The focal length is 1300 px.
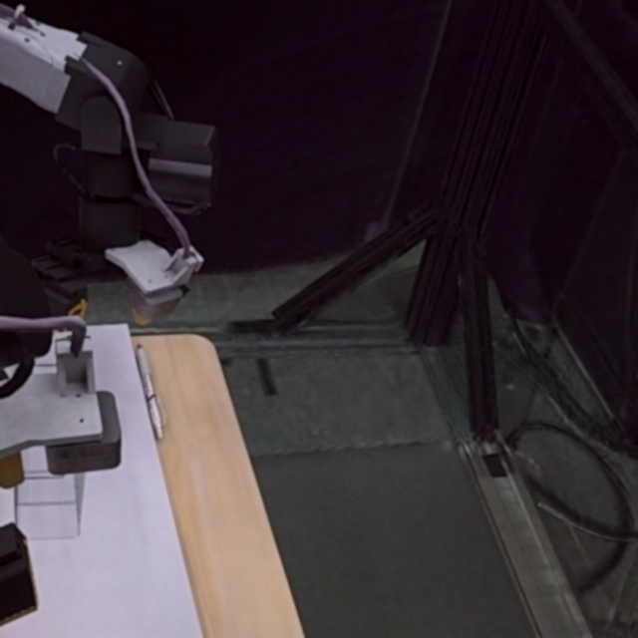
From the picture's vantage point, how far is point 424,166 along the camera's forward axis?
2742mm

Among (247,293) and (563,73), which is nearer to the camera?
(563,73)

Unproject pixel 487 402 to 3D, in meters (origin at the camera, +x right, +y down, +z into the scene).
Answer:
(0.302, 0.149, 2.323)

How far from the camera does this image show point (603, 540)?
2231mm

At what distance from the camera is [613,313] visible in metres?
2.406

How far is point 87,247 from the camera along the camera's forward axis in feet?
4.061

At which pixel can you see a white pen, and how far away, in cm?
(156,412), 135.5 cm

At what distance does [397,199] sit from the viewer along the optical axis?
2.778 m

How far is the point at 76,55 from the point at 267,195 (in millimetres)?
1369

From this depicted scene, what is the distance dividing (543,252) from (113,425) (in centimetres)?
192.2

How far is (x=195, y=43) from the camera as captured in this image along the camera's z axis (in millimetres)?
2239

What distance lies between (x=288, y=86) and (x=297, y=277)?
1.467ft

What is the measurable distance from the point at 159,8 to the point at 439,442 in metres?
0.905

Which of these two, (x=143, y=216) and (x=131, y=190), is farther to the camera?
(x=143, y=216)

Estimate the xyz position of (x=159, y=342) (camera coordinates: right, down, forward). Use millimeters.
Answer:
(-179, 26, 1456)

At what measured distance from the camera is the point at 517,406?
8.095 feet

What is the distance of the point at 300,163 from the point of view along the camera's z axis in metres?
2.492

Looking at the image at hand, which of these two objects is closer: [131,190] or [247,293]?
[131,190]
